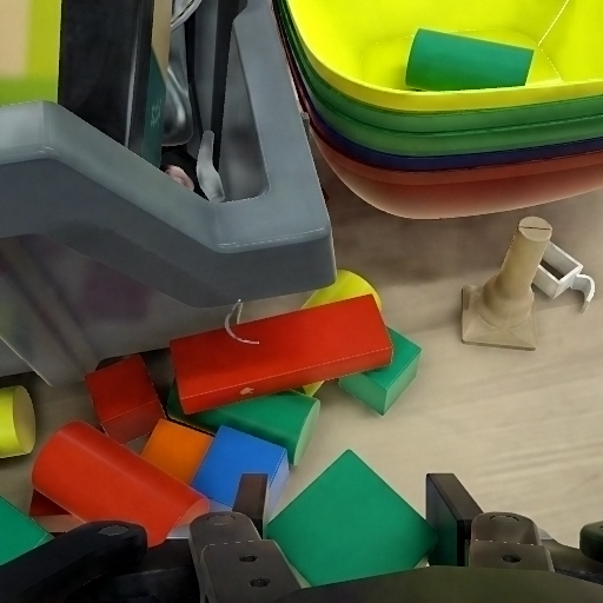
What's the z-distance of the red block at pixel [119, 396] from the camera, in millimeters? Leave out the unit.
305
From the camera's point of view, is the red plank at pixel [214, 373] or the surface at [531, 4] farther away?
surface at [531, 4]
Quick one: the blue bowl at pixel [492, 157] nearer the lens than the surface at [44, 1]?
No.
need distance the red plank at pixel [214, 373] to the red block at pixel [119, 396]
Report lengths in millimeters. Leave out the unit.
47
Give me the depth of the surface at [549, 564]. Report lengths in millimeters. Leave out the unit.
103
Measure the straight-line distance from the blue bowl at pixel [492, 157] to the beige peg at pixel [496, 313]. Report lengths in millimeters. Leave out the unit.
78
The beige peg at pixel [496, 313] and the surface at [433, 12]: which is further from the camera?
surface at [433, 12]
